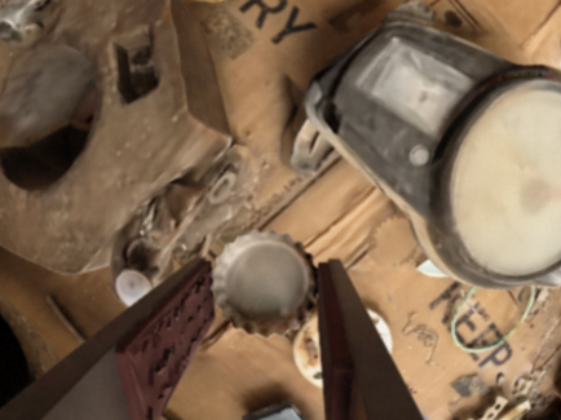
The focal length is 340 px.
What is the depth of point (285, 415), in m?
0.21
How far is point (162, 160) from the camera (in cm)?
12.1
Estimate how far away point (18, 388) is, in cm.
19.9
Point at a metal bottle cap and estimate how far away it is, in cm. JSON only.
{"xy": [263, 291], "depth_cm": 10.0}
